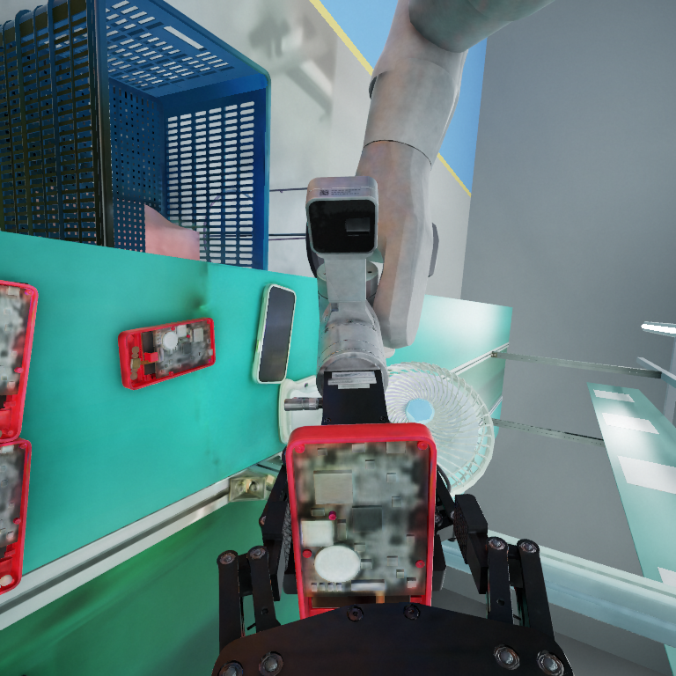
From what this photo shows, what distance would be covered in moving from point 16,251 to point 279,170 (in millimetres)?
1603

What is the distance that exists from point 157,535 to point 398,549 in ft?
1.391

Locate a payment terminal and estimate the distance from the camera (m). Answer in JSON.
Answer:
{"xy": [147, 363], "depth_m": 0.455}

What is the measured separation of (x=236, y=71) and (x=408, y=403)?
3.191 ft

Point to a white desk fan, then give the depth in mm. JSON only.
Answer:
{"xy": [454, 451], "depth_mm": 564}

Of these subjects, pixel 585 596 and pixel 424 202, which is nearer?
pixel 424 202

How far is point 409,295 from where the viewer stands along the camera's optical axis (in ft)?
1.246

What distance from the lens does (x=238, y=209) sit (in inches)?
46.61

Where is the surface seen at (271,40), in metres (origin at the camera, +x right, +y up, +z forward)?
(-0.265, 1.185, 1.679)

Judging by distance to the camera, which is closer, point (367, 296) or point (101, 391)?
point (367, 296)

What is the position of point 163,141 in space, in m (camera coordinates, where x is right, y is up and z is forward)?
(-0.535, 0.602, 1.288)

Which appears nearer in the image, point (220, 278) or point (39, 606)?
point (39, 606)

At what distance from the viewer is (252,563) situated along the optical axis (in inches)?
5.64

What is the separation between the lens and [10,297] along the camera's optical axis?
32.4 cm

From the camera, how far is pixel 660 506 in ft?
3.862

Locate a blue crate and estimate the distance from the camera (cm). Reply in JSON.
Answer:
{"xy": [216, 84], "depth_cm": 114.7}

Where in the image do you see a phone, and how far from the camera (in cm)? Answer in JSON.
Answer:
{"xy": [278, 337], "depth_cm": 66.1}

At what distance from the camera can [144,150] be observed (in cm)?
123.8

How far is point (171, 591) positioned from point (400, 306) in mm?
483

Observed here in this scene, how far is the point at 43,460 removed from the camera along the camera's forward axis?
0.385 metres

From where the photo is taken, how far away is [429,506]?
0.591 feet
